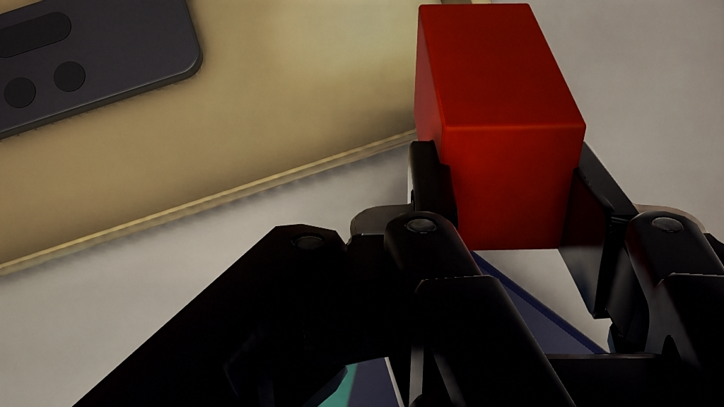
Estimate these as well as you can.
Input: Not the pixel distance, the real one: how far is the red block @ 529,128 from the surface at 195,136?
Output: Close to 184 millimeters.
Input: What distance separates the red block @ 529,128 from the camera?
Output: I'd estimate 152 millimeters.
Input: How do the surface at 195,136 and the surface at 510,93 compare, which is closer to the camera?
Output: Pretty sure it's the surface at 510,93.
